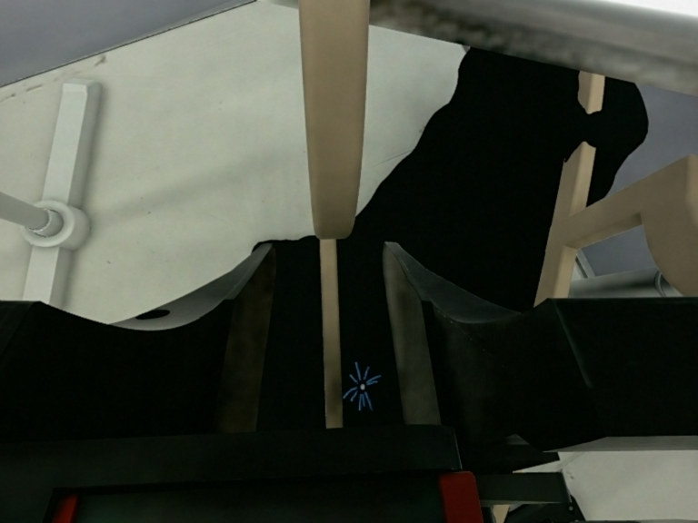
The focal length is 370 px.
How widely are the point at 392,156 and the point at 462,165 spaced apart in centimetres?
22.3

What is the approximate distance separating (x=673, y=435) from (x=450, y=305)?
5.0cm

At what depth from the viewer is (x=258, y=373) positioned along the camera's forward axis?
0.122m

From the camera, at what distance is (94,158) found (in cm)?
45.3

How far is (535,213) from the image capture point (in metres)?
0.198

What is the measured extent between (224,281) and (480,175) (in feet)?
0.676

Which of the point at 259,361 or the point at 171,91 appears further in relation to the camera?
the point at 171,91

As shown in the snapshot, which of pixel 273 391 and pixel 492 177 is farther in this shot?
pixel 273 391

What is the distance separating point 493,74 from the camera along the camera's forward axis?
10.22 inches

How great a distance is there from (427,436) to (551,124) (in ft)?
0.653

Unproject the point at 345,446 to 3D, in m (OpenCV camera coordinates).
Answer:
(0.000, 0.013, 0.027)

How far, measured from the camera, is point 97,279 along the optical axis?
434 mm

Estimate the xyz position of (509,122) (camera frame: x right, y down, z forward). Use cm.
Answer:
(10.0, -8.7, 23.0)

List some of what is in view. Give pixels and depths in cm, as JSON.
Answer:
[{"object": "beige hanger", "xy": [339, 138], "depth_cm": 4.3}]

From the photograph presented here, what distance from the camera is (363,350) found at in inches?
14.71

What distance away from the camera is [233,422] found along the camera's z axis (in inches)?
3.49

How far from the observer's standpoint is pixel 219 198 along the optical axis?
45.8 cm

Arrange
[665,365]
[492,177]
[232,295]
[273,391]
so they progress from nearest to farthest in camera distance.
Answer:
1. [665,365]
2. [232,295]
3. [492,177]
4. [273,391]
